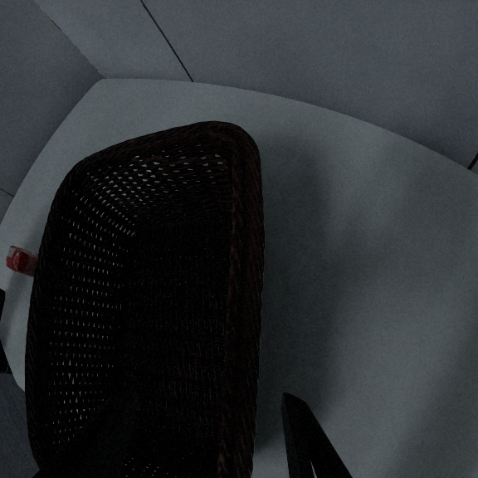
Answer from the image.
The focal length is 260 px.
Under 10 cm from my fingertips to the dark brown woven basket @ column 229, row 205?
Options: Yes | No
No
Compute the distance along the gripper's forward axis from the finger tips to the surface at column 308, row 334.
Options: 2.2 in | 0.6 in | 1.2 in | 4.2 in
4.2 in
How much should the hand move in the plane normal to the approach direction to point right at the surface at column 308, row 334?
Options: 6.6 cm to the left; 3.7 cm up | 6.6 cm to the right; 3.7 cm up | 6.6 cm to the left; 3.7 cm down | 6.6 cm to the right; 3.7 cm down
6.6 cm to the right; 3.7 cm down
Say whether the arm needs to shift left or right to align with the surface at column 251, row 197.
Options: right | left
right
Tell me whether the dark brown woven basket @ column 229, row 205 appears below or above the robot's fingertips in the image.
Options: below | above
above
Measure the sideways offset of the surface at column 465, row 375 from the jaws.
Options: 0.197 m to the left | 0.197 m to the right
0.197 m to the right
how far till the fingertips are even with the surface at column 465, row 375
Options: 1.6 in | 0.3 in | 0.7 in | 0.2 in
1.6 in
